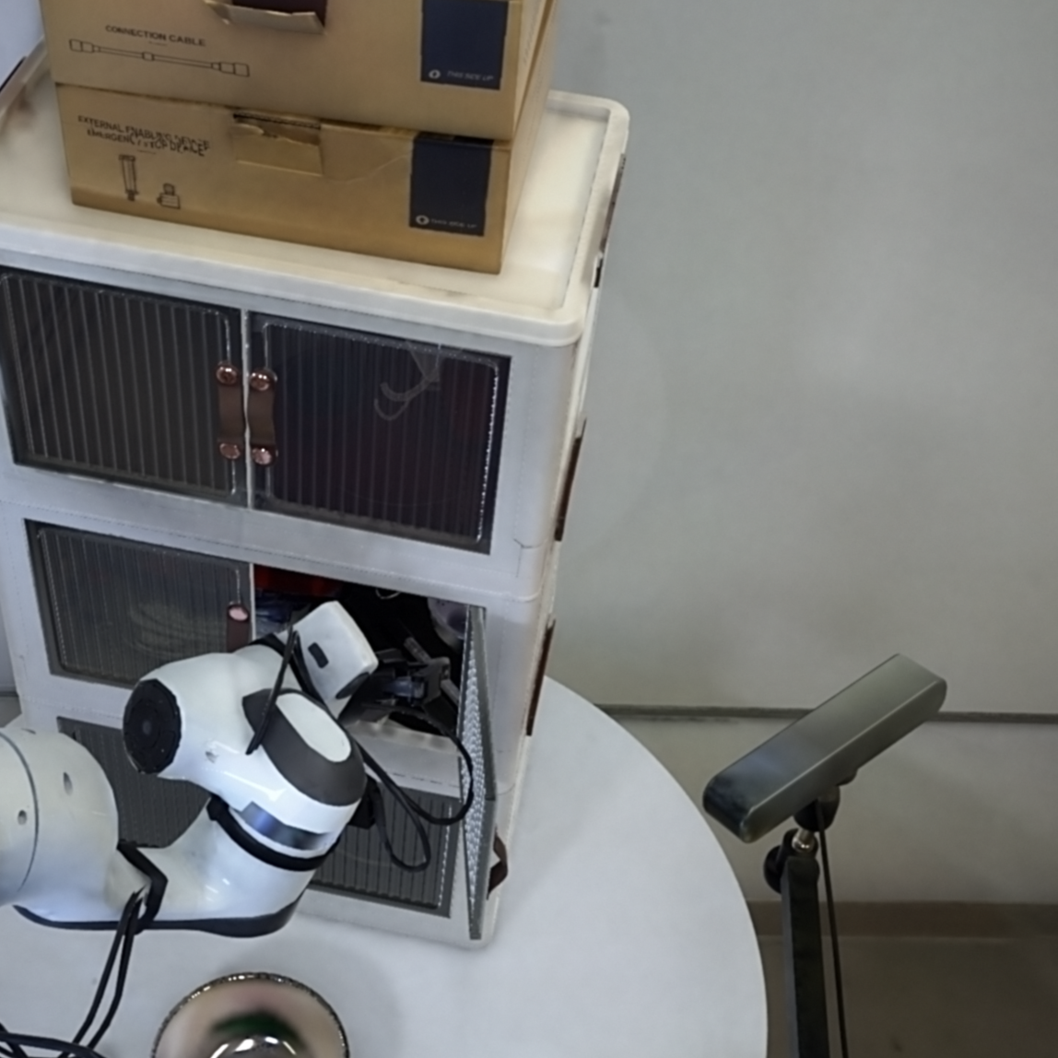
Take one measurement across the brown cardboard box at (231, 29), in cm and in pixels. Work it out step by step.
Actual size ≈ 32.5 cm
Edge pixels: (43, 29), (539, 29)
Size in the image = 539 − 43 = 496 px
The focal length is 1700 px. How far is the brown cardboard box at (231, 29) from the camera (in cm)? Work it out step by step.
Depth = focal length × actual size ÷ size in the image = 1700 × 32.5 ÷ 496 = 111.4 cm
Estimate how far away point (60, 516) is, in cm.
139.4
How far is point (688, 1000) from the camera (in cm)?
171.1
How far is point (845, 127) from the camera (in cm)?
156.6
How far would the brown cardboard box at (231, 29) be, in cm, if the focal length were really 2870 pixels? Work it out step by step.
Depth = focal length × actual size ÷ size in the image = 2870 × 32.5 ÷ 496 = 188.1 cm
